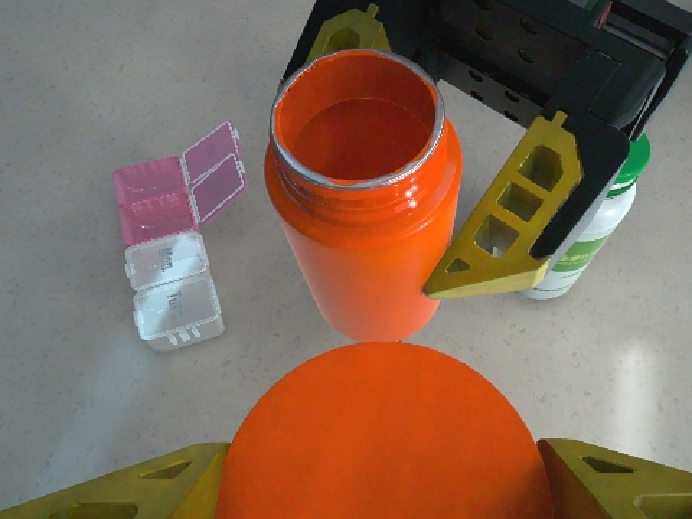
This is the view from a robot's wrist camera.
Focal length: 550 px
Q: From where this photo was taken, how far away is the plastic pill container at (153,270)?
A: Depth: 29.2 cm.
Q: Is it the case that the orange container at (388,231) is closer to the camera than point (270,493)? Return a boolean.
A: false
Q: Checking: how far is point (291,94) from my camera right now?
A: About 13.5 cm from the camera.
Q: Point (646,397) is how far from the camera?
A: About 28.1 cm from the camera.
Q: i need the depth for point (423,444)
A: Point (423,444) sits about 8.5 cm away.
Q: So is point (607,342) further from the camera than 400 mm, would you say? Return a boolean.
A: false
